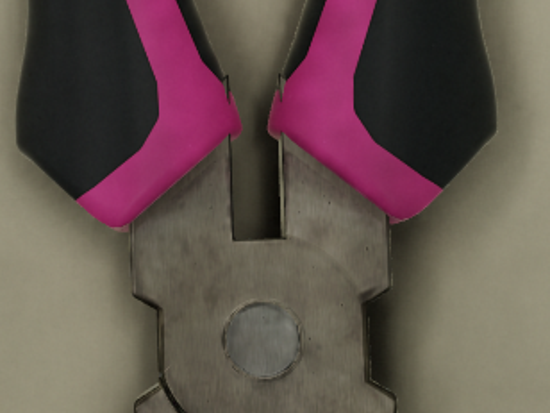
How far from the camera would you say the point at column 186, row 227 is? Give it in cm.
The point at column 186, row 227 sits 16.8 cm from the camera.

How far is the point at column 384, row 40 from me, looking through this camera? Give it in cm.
The camera sees the point at column 384, row 40 at a depth of 16.6 cm.

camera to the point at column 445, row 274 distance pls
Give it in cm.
The distance between the camera and the point at column 445, row 274 comes out to 18.2 cm.

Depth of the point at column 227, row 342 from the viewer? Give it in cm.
The range from the camera to the point at column 227, row 342 is 16.7 cm.

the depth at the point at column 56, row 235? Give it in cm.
In camera coordinates, the point at column 56, row 235 has a depth of 18.0 cm.

